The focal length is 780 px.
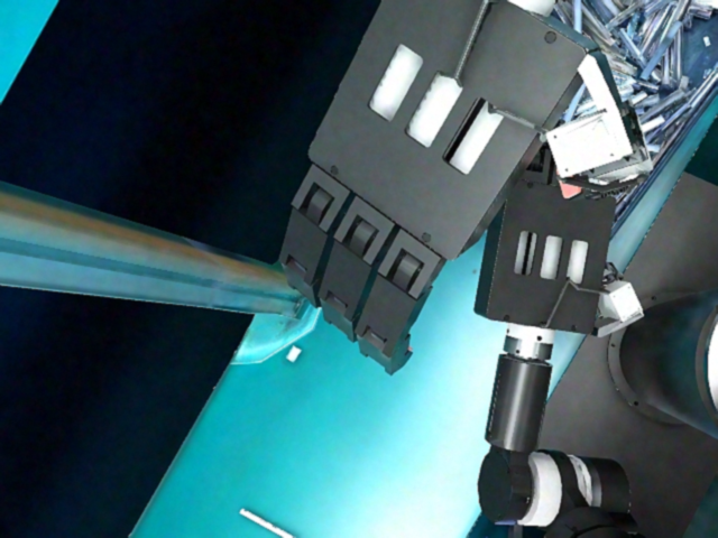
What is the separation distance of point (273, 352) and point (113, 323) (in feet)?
0.769

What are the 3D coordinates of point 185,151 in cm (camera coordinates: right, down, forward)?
(-23.8, -16.1, 106.8)

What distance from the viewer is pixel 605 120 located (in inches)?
14.24

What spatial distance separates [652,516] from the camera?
1183 millimetres

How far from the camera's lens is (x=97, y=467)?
3.453ft

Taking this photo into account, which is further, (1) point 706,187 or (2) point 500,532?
(2) point 500,532

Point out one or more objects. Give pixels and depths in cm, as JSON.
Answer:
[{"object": "grey post", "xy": [33, 243], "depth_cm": 43.3}, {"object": "metal bar", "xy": [670, 36], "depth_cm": 90.7}]

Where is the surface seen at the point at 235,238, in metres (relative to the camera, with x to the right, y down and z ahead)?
(-0.166, -0.041, 1.041)

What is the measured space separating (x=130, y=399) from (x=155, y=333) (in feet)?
0.313

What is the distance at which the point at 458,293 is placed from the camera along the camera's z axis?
3.180ft

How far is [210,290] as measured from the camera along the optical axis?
27.15 inches

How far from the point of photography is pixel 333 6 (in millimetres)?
1042

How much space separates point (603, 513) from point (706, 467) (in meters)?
0.582

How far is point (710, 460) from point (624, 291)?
0.597m

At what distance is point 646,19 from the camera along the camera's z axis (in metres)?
0.929

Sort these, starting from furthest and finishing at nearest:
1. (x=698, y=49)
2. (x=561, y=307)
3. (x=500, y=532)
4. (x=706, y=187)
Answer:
1. (x=500, y=532)
2. (x=706, y=187)
3. (x=698, y=49)
4. (x=561, y=307)

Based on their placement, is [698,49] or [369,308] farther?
[698,49]

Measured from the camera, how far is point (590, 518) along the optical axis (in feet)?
2.221
